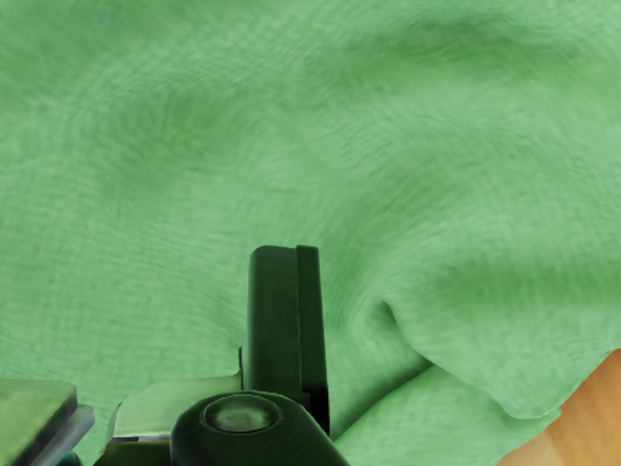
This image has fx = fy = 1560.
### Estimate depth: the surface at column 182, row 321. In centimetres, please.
25.3 centimeters

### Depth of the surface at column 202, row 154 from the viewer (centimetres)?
23.2 centimeters

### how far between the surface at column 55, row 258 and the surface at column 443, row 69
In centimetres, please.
6.9 centimeters

